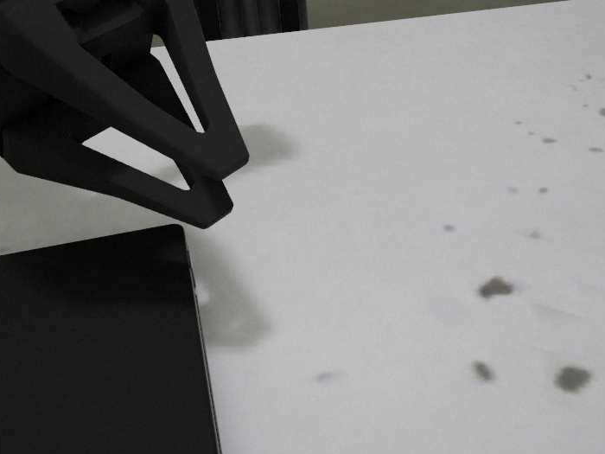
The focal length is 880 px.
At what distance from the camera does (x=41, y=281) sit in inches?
12.53

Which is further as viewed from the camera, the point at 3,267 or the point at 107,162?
the point at 3,267

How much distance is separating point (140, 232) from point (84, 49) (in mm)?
82

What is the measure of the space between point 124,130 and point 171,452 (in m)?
0.10

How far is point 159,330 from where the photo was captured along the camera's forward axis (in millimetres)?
291

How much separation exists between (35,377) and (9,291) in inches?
1.90

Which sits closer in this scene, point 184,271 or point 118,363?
point 118,363

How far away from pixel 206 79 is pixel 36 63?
0.05 m

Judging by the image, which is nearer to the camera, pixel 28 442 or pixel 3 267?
pixel 28 442

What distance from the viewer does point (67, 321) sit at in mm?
299

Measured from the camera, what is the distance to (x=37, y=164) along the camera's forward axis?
307 mm

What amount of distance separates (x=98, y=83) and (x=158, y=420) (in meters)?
0.10

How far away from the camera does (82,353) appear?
28.6 centimetres

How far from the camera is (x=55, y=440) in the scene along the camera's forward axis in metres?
0.26

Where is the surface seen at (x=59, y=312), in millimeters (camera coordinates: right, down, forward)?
(-83, 29, 303)

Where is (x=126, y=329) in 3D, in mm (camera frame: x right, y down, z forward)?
(-58, 34, 293)

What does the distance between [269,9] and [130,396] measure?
1.793 feet

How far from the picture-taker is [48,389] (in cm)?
27.4

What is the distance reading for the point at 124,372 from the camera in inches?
10.90

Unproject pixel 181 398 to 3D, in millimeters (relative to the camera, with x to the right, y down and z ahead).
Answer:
(-36, 51, 266)

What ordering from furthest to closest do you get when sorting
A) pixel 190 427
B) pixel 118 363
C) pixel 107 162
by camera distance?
1. pixel 107 162
2. pixel 118 363
3. pixel 190 427

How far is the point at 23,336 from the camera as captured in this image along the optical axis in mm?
295

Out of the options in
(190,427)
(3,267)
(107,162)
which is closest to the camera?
(190,427)
